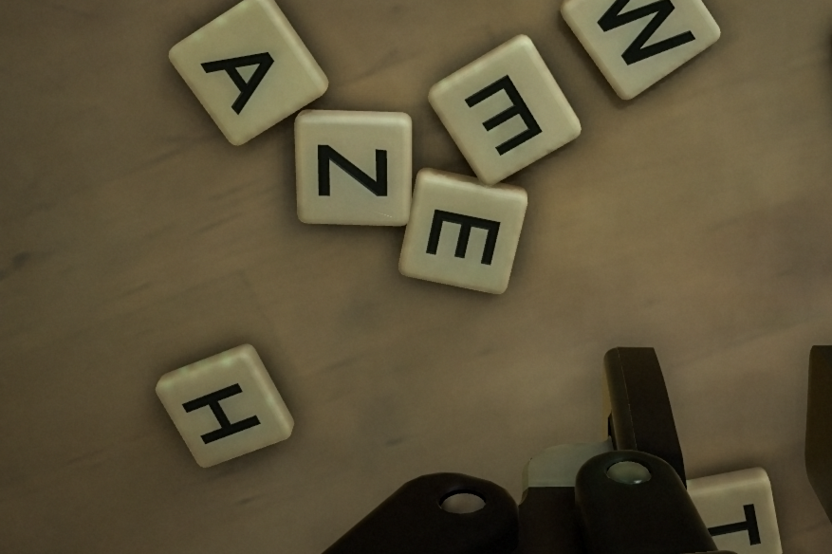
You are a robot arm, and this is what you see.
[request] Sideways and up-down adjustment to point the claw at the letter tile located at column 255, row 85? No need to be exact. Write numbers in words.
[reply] left by seven centimetres, up by five centimetres
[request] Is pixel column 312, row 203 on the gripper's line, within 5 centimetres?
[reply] no
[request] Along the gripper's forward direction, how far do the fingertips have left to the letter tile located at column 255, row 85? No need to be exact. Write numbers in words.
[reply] two centimetres
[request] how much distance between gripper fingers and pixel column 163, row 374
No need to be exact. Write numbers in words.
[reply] ten centimetres
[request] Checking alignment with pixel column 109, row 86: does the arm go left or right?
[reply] left
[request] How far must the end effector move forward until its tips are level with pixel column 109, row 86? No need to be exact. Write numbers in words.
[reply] two centimetres
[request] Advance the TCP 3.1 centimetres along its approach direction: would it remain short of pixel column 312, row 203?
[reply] no
